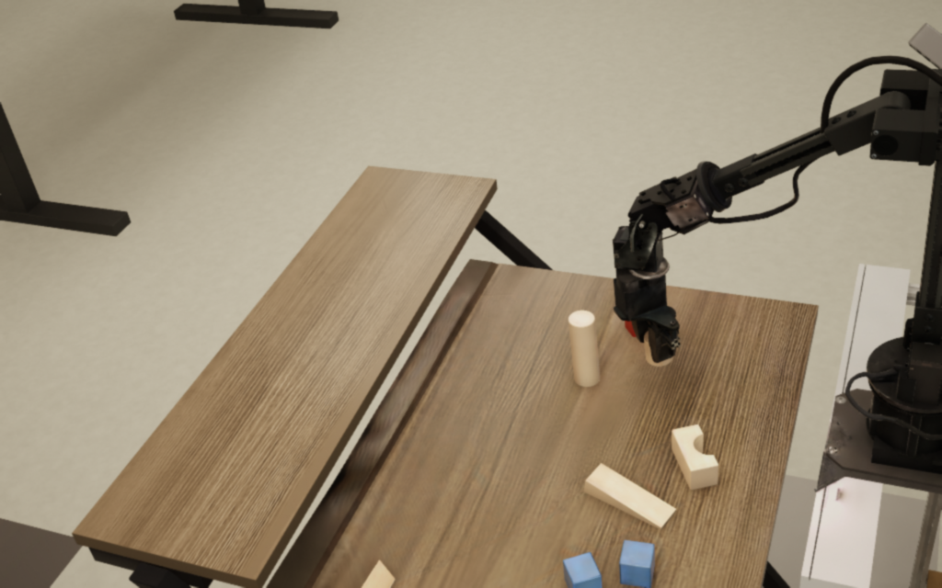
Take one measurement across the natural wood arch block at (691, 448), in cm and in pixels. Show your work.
Real size ≈ 6.7 cm
Edges: (681, 427), (708, 486)
Apparent size = √((708 − 681)² + (486 − 427)²) = 65 px
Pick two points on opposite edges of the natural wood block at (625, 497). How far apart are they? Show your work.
Real size ≈ 9.1 cm
Edges: (589, 475), (667, 522)
Apparent size = √((667 − 589)² + (522 − 475)²) = 91 px
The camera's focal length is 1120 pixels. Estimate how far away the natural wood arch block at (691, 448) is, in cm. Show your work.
Depth = focal length × real size ÷ apparent size = 1120 × 6.7 ÷ 65 = 115.4 cm
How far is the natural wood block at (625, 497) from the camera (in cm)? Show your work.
Depth = focal length × real size ÷ apparent size = 1120 × 9.1 ÷ 91 = 112.0 cm
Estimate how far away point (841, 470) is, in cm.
112.7
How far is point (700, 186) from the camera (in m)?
1.026
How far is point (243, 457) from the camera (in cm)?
104.8
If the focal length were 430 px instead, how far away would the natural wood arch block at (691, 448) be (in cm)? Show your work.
Depth = focal length × real size ÷ apparent size = 430 × 6.7 ÷ 65 = 44.3 cm
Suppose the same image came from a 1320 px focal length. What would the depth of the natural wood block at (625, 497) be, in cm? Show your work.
Depth = focal length × real size ÷ apparent size = 1320 × 9.1 ÷ 91 = 132.0 cm
